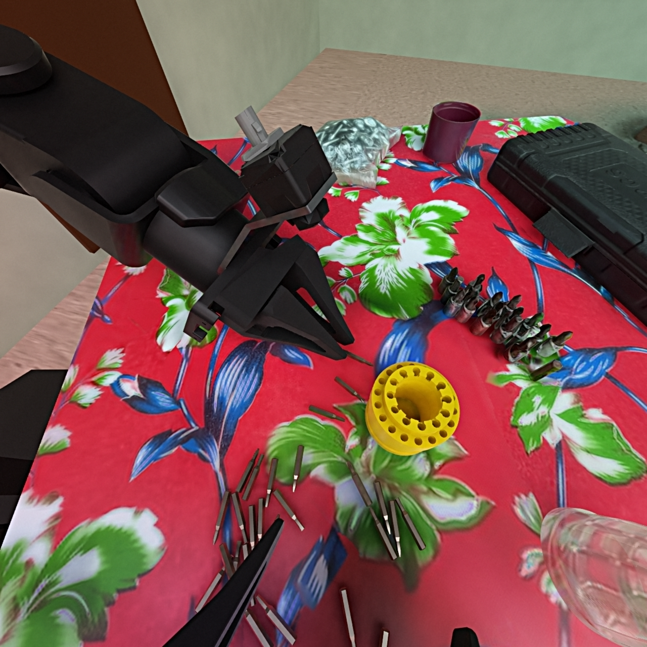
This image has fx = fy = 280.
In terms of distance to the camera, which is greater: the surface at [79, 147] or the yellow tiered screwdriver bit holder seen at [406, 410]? It would be the yellow tiered screwdriver bit holder seen at [406, 410].
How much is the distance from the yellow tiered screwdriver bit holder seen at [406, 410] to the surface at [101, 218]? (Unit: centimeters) Estimated: 20.9cm.
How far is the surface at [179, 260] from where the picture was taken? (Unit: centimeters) Close to 16.1cm.
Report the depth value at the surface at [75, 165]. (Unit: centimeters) Approximately 13.1cm.
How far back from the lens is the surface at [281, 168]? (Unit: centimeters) 9.6cm.
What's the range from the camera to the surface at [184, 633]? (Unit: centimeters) 8.6cm from the camera.
